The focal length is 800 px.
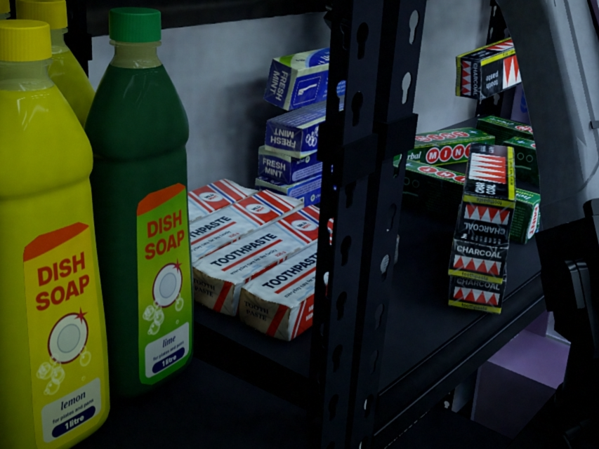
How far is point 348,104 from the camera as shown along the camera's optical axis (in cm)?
44.1

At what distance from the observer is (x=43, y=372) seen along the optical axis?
481mm

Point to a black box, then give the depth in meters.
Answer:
(498, 163), 0.790 meters

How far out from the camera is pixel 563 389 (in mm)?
563

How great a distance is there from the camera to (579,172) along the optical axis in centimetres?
52.5

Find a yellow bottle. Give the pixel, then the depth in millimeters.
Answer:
(40,170), 439 millimeters

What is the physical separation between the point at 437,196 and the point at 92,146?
1.697 feet

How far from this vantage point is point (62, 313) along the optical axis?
0.481 meters

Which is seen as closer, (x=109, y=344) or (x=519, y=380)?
(x=109, y=344)

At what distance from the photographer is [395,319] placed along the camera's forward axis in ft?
2.329

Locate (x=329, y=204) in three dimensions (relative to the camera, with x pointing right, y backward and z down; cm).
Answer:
(1.9, -50.5, -1.3)

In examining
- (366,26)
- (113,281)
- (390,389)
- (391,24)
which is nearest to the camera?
(366,26)

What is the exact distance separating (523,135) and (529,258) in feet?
1.124

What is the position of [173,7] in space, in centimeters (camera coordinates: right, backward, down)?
(-12.9, -81.5, -22.2)

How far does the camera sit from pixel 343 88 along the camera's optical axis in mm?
950

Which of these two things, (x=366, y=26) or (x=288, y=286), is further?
(x=288, y=286)

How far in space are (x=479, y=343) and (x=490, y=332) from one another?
2.3cm

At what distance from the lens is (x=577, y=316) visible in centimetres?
52.1

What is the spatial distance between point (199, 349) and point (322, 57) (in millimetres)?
386
